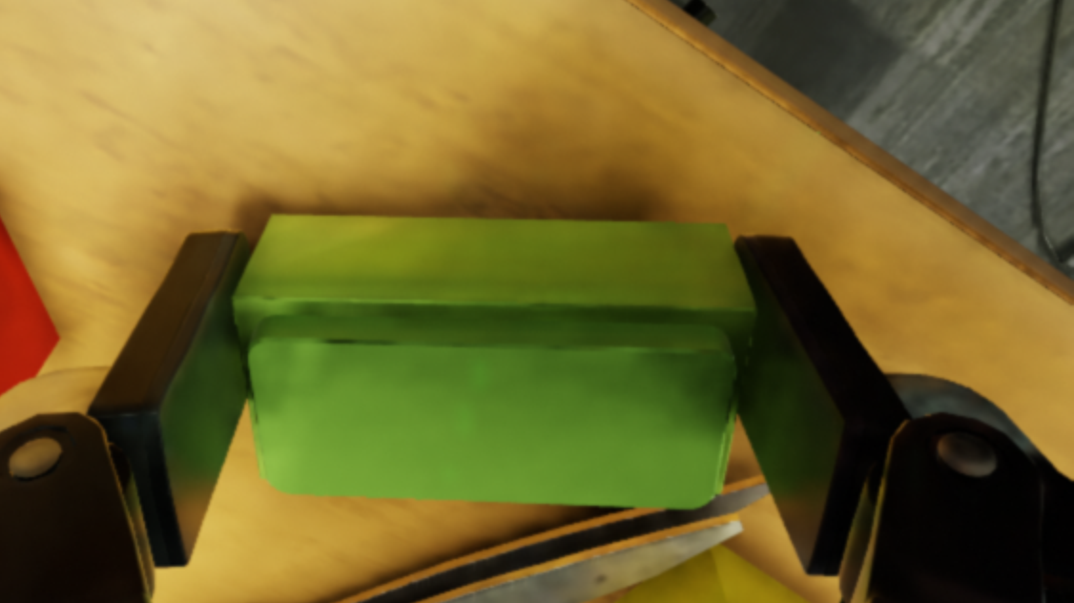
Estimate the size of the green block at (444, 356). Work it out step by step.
Real span ≈ 6.0 cm
Endpoints: (240, 349), (745, 368)
Span in pixels = sqrt((745 - 240)^2 + (368 - 349)^2) = 505 px
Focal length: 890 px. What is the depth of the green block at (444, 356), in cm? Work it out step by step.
Depth = focal length * real span / span in pixels = 890 * 6.0 / 505 = 10.6 cm
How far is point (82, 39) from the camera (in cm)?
11.8
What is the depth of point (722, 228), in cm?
12.1
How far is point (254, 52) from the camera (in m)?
0.119
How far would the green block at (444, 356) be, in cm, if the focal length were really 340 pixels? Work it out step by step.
Depth = focal length * real span / span in pixels = 340 * 6.0 / 505 = 4.0 cm
